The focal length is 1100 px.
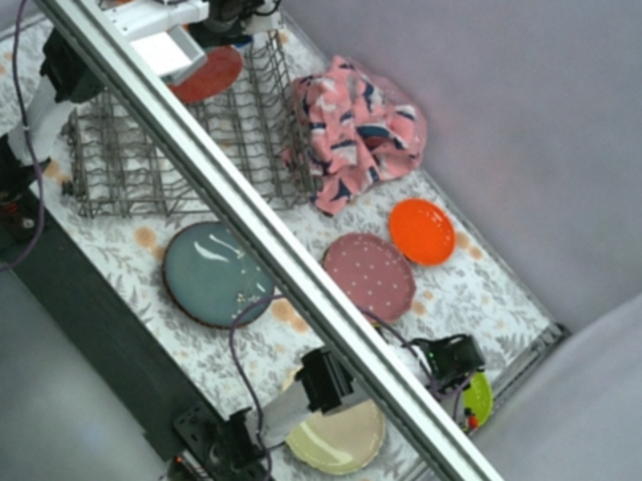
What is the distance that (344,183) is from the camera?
222.7 cm

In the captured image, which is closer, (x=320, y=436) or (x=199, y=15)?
(x=199, y=15)

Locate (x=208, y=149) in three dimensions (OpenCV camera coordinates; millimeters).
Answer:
(-95, -78, 936)

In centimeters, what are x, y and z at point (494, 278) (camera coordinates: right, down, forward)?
(36.1, 8.0, 229.5)

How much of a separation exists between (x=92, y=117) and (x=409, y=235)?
26.57 inches

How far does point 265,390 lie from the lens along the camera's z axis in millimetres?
1986

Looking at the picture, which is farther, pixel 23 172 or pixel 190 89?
pixel 190 89

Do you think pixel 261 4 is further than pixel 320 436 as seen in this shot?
No

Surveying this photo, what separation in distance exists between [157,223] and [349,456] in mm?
556

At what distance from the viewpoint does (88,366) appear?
6.163 ft

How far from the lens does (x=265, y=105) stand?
2262 mm

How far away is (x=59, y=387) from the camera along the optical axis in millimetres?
1843

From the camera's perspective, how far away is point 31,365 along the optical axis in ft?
6.039

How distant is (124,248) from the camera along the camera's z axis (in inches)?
78.62

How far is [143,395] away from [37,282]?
0.884 ft

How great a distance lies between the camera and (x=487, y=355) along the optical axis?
2206 mm

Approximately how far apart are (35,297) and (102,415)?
0.237 m
